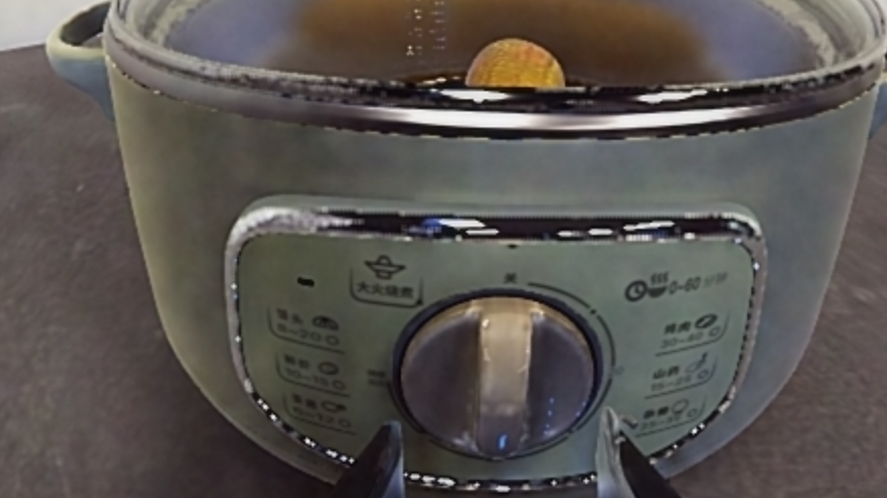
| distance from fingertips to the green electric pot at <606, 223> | 5 cm |
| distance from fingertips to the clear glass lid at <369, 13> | 9 cm |
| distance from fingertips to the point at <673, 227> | 5 cm |
